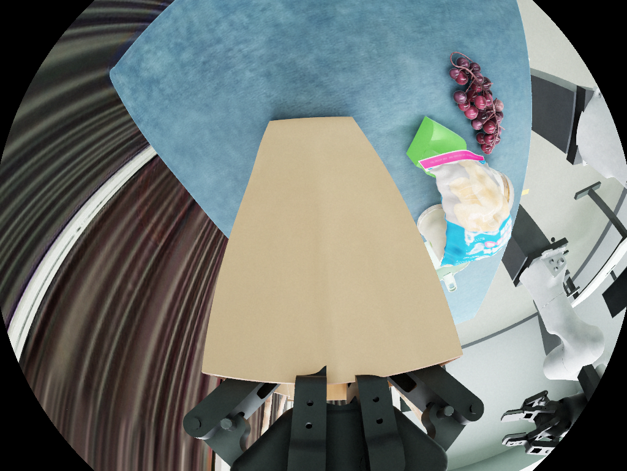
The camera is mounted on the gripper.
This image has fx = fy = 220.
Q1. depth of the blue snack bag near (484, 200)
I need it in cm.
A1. About 19.4 centimetres.

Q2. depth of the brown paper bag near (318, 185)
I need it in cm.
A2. About 15.7 centimetres.

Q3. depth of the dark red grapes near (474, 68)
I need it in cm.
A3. About 16.1 centimetres.

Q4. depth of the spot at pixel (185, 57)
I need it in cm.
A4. About 17.5 centimetres.

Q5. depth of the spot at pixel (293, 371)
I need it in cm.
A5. About 7.7 centimetres.

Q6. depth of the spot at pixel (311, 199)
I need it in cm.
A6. About 14.8 centimetres.

